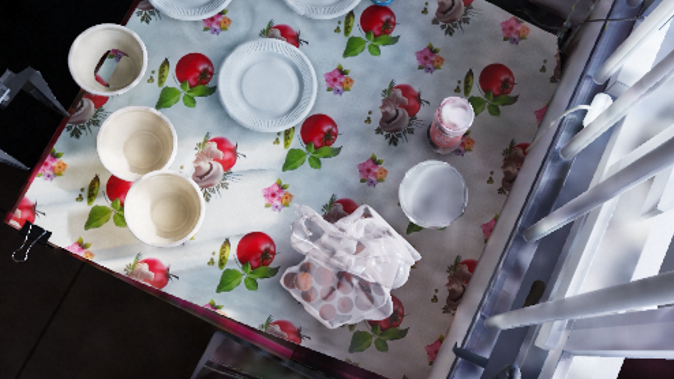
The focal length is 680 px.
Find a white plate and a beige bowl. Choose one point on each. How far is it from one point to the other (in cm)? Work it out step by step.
White plate: pixel (268, 83), depth ≈ 127.0 cm
Beige bowl: pixel (158, 207), depth ≈ 121.4 cm
Offset across the image ≈ 30.0 cm
Depth offset = 127.0 - 121.4 = 5.6 cm
Distance = sqrt(offset across the image^2 + depth offset^2) = sqrt(30.0^2 + 5.6^2) = 30.5 cm
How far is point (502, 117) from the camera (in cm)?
131.3
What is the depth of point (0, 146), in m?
1.65
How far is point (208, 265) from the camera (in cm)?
121.5
